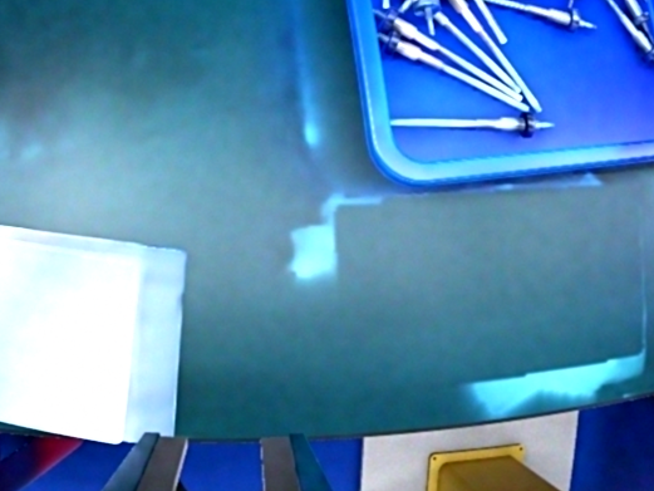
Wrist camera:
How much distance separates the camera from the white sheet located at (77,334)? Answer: 28.1 cm
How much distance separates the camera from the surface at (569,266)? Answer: 32.8 cm
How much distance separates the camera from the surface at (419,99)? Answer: 31.2 cm
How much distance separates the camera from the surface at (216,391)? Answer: 29.8 cm
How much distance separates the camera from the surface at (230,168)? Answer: 29.9 cm
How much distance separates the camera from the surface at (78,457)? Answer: 100.6 cm
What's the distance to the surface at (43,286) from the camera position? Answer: 27.8 cm
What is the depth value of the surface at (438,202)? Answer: 31.6 cm
